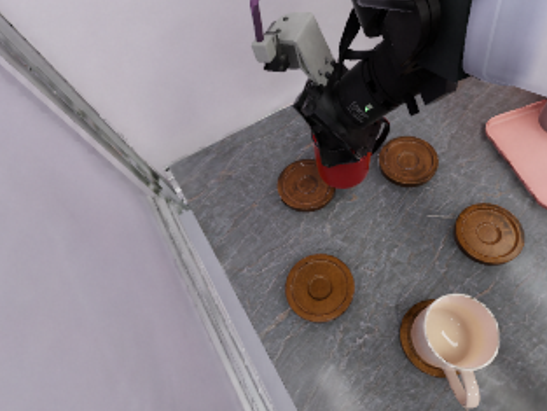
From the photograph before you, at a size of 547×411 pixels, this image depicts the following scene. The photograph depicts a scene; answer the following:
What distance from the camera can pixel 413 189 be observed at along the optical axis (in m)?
0.507

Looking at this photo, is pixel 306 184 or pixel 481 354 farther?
pixel 306 184

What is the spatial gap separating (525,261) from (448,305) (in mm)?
177

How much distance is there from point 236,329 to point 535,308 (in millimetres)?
516

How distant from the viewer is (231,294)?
23.95 inches

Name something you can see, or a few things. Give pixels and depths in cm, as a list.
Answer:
- pink tray (526, 153): 48.9 cm
- brown coaster (406, 165): 52.9 cm
- white cup (456, 345): 35.1 cm

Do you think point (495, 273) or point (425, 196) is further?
point (425, 196)

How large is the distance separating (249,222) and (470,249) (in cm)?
37.9

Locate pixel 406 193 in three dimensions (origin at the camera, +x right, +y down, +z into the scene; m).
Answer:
(0.244, -0.019, 0.506)

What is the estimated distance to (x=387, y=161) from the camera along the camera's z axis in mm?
538

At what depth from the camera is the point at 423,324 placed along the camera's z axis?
307 millimetres

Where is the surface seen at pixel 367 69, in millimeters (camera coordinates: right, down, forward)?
(89, -121, 277)

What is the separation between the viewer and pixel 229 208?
56.8 cm

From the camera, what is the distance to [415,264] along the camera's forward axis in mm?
437

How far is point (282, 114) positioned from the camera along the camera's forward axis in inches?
26.08

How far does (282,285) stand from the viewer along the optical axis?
470 millimetres

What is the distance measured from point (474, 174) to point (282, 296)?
0.412 m
